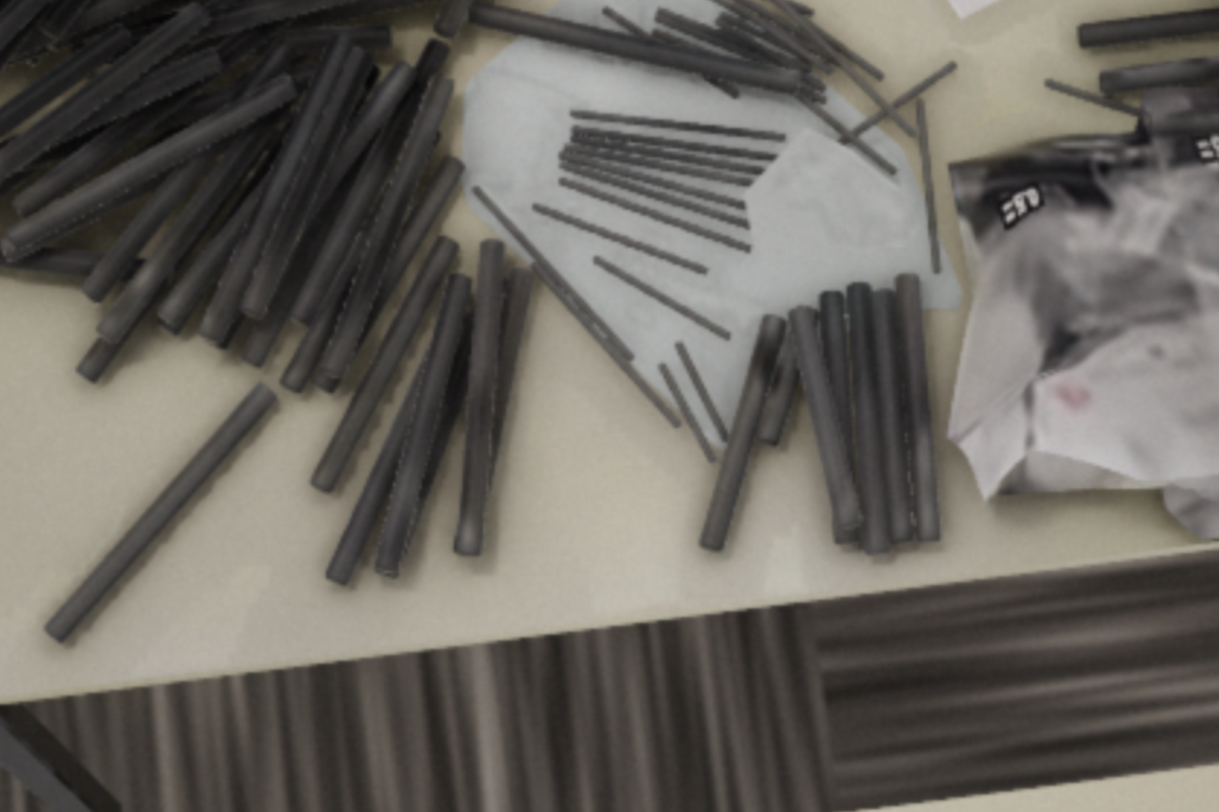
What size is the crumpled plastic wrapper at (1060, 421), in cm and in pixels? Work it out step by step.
True size: about 8.8 cm
Edges: (954, 443), (1160, 402)
Size in the image = sqrt((1160 - 954)^2 + (443 - 402)^2) = 210 px
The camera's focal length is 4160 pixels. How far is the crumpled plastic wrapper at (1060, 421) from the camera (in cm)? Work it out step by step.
Depth = focal length * true size / size in the image = 4160 * 8.8 / 210 = 174.3 cm
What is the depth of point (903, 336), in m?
1.775
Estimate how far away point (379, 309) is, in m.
1.778
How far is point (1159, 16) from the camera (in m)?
1.805
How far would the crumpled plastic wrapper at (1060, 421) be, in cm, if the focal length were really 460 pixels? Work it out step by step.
Depth = focal length * true size / size in the image = 460 * 8.8 / 210 = 19.3 cm
